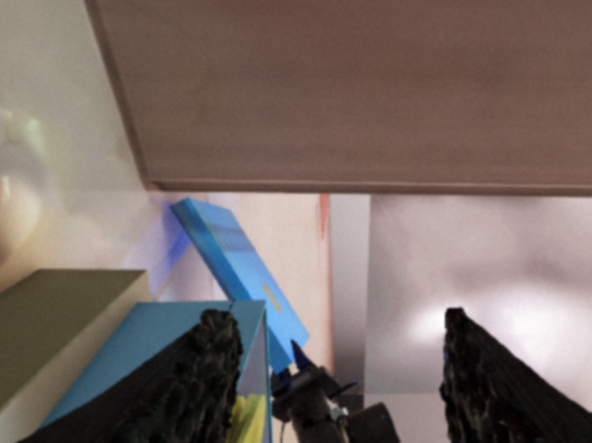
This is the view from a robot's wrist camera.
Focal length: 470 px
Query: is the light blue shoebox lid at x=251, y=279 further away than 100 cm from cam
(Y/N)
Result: N
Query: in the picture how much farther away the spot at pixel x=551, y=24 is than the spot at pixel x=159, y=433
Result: Around 39.4 cm
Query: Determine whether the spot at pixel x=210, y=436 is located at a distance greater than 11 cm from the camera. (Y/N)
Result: N
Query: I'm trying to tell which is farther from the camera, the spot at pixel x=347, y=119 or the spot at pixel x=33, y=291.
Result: The spot at pixel x=347, y=119
